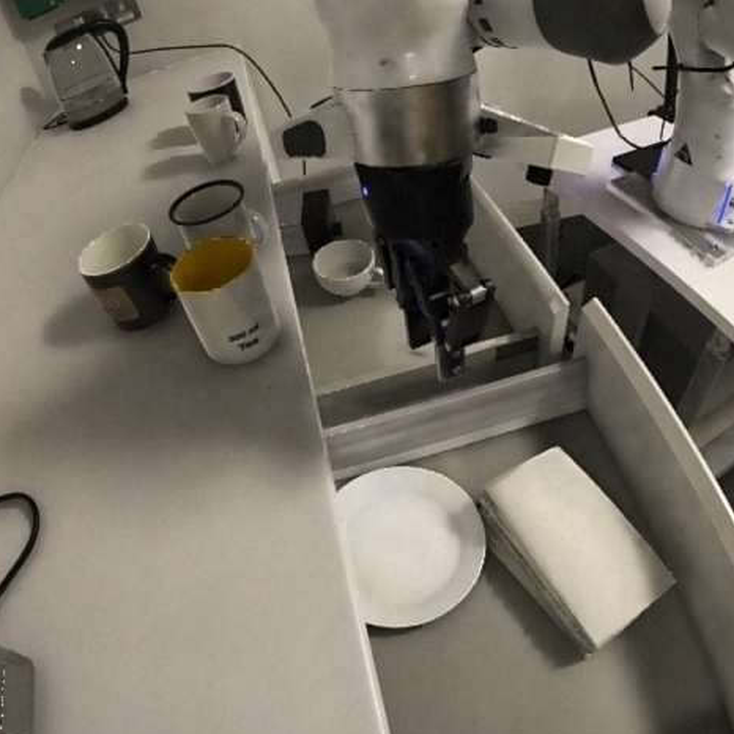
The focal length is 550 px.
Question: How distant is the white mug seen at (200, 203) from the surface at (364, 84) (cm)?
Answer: 41.7

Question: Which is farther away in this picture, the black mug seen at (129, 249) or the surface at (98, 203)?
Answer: surface at (98, 203)

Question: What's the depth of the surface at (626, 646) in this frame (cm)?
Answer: 47.5

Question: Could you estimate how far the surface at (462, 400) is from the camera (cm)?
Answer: 62.4

